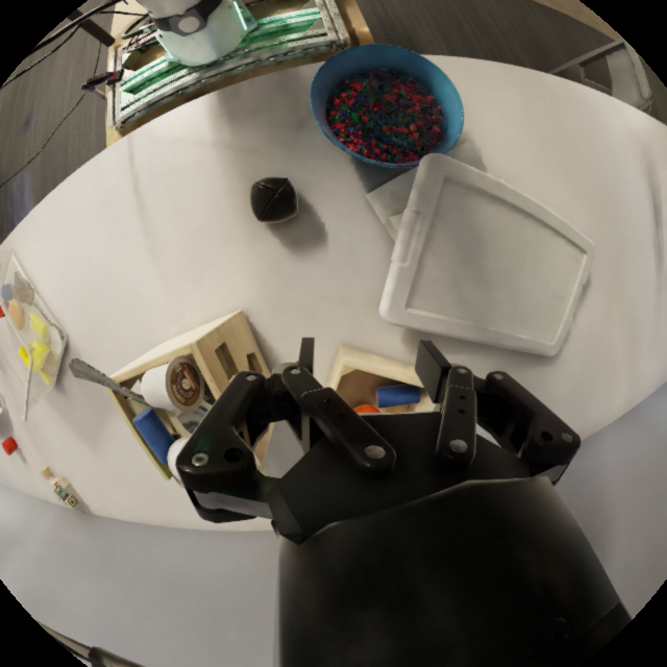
The white container seen at x=181, y=378 is at a depth of 218 millimeters.
The depth of the rectangular plastic lid seen at x=458, y=201 is 265 millimeters.
The blue bowl seen at x=363, y=58 appears at a camera distance of 229 millimeters.
From the white container seen at x=181, y=378 to the blue bowl seen at x=363, y=58 it is 405 millimeters.
The surface at x=369, y=306 has a depth from the camera of 362 millimeters.
